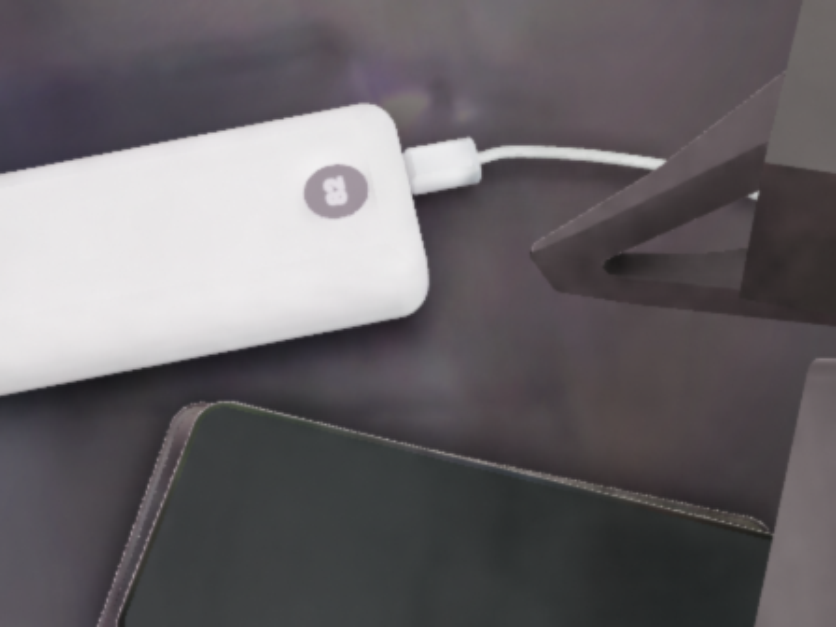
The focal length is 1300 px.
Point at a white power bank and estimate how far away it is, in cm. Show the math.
Location: (53, 284)
Opposite edges: (138, 147), (180, 359)
Span in the image = √((180 - 138)² + (359 - 147)²) = 216 px
Real span ≈ 6.6 cm
Depth = focal length × real span / span in the image = 1300 × 6.6 / 216 = 39.7 cm
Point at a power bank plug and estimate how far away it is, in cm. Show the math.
Location: (446, 159)
Opposite edges: (438, 144), (446, 188)
Span in the image = √((446 - 438)² + (188 - 144)²) = 45 px
Real span ≈ 1.4 cm
Depth = focal length × real span / span in the image = 1300 × 1.4 / 45 = 40.4 cm
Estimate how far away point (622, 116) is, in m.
0.416
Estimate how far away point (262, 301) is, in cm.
36.6
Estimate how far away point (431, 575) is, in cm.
33.4
